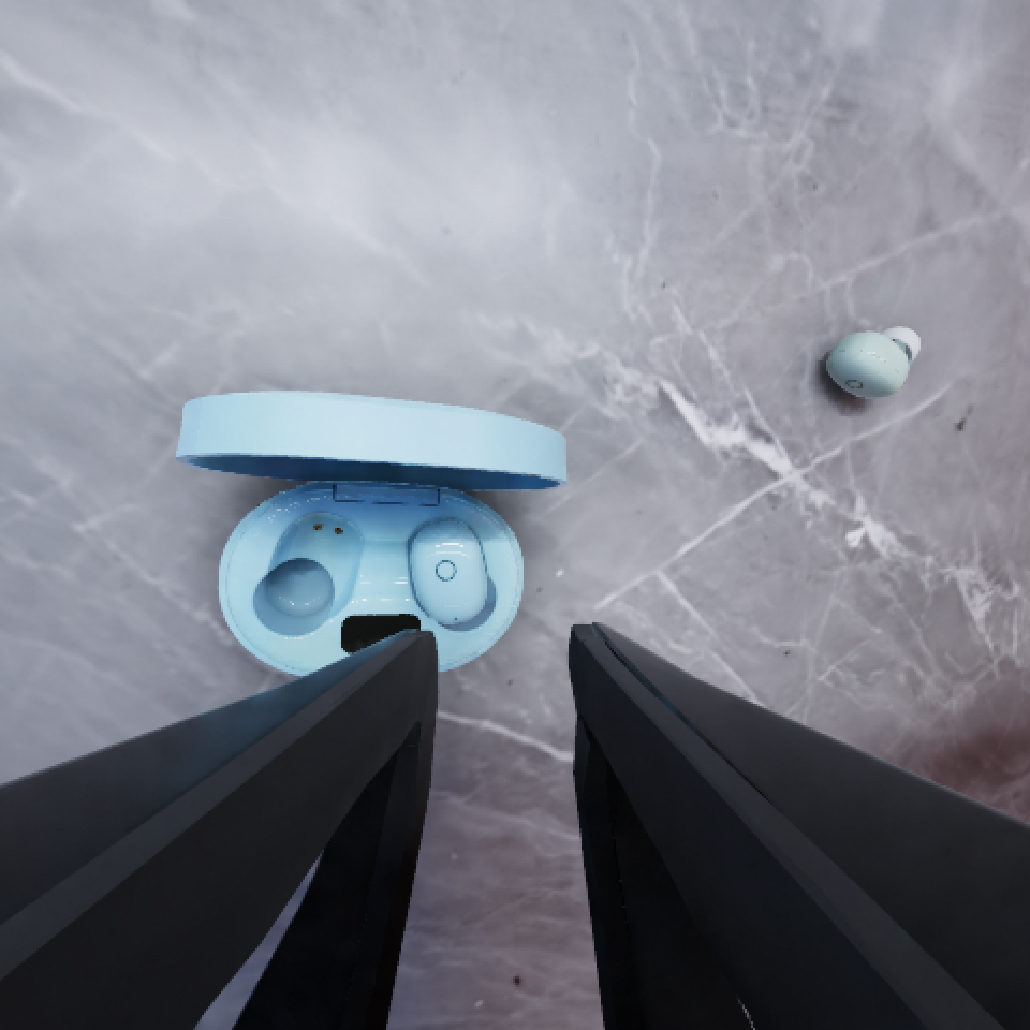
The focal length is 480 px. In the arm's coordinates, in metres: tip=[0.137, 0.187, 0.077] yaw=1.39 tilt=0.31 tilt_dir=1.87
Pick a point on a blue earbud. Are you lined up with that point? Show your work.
Blue earbud: pixel (460, 576)
Going straight down, the gripper lands at: (473, 615)
Offset right in the picture: about -0.003 m
Offset up in the picture: about 0.010 m
Picture right, in the arm's axes = (cos(yaw), sin(yaw)) = (cos(1.39), sin(1.39)) = (0.180, 0.984)
Picture up, in the arm's axes = (-sin(yaw), cos(yaw)) = (-0.984, 0.180)
Move = offset right * picture right + offset up * picture up = -0.003 * (0.180, 0.984) + 0.010 * (-0.984, 0.180) = (-0.010, -0.001) m
Target = tip + move = (0.137, 0.187) + (-0.010, -0.001) = (0.127, 0.186) m
Length of the move = sqrt((-0.010)^2 + (-0.001)^2) = 0.010 m
Lined up (within 0.02 m)? 0.010 < 0.02, so yes
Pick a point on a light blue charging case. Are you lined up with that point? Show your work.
Light blue charging case: pixel (340, 561)
Going straight down, the gripper lands at: (473, 615)
Offset right in the picture: about -0.025 m
Offset up in the picture: about 0.011 m
Picture right, in the arm's axes = (cos(yaw), sin(yaw)) = (cos(1.39), sin(1.39)) = (0.180, 0.984)
Picture up, in the arm's axes = (-sin(yaw), cos(yaw)) = (-0.984, 0.180)
Move = offset right * picture right + offset up * picture up = -0.025 * (0.180, 0.984) + 0.011 * (-0.984, 0.180) = (-0.015, -0.023) m
Target = tip + move = (0.137, 0.187) + (-0.015, -0.023) = (0.122, 0.164) m
Length of the move = sqrt((-0.015)^2 + (-0.023)^2) = 0.027 m
Lined up (within 0.02 m)? 0.027 >= 0.02, so no
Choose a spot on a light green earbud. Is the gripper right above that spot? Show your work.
Light green earbud: pixel (863, 372)
Going straight down, the gripper lands at: (473, 615)
Offset right in the picture: about 0.110 m
Offset up in the picture: about 0.055 m
Picture right, in the arm's axes = (cos(yaw), sin(yaw)) = (cos(1.39), sin(1.39)) = (0.180, 0.984)
Picture up, in the arm's axes = (-sin(yaw), cos(yaw)) = (-0.984, 0.180)
Move = offset right * picture right + offset up * picture up = 0.110 * (0.180, 0.984) + 0.055 * (-0.984, 0.180) = (-0.034, 0.118) m
Target = tip + move = (0.137, 0.187) + (-0.034, 0.118) = (0.103, 0.305) m
Length of the move = sqrt((-0.034)^2 + 0.118^2) = 0.123 m
Lined up (within 0.02 m)? 0.123 >= 0.02, so no
